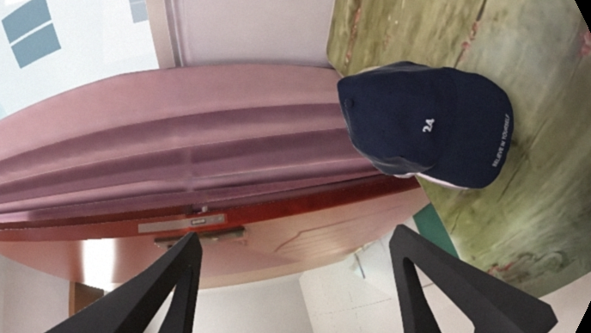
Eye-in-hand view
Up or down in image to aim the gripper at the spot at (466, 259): down
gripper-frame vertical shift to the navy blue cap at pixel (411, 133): 2.2 cm down
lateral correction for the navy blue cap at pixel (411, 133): right
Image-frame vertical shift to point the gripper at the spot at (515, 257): down
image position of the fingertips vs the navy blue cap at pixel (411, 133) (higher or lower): lower
